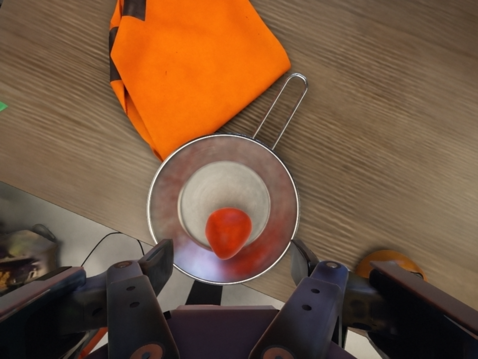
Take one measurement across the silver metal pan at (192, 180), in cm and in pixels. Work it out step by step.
Actual size ≈ 12.4 cm
Edges: (212, 133), (288, 250)
Size in the image = √((288 − 212)² + (250 − 133)²) = 140 px
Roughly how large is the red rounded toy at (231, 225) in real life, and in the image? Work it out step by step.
Actual size ≈ 4.1 cm
Edges: (211, 246), (245, 212)
Size in the image = √((245 − 211)² + (246 − 212)²) = 48 px
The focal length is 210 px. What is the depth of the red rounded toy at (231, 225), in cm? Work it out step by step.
Distance = focal length × actual size ÷ size in the image = 210 × 4.1 ÷ 48 = 17.9 cm
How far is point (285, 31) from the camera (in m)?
0.204
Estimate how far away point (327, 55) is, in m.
0.205
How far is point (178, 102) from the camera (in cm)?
19.5
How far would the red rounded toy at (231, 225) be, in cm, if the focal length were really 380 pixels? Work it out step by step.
Distance = focal length × actual size ÷ size in the image = 380 × 4.1 ÷ 48 = 32.5 cm
